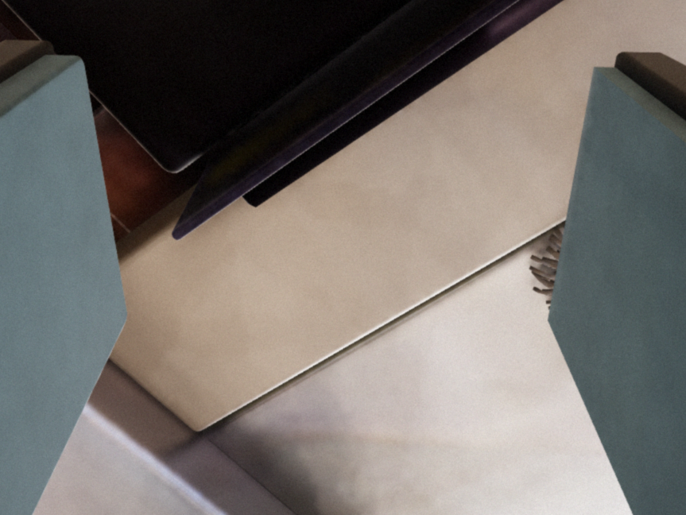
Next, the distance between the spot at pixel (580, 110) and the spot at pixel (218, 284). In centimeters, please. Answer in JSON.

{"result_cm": 8.4}

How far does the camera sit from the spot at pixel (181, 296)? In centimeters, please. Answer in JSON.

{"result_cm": 16.0}

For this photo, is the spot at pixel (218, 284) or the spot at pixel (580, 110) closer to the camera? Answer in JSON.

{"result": "spot at pixel (580, 110)"}

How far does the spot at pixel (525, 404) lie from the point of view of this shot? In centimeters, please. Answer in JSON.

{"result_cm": 17.4}

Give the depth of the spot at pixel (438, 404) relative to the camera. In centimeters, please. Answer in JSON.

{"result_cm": 17.5}

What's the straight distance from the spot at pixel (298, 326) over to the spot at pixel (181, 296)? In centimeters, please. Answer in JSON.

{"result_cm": 2.7}

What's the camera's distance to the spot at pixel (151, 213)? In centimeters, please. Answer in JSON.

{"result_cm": 17.0}

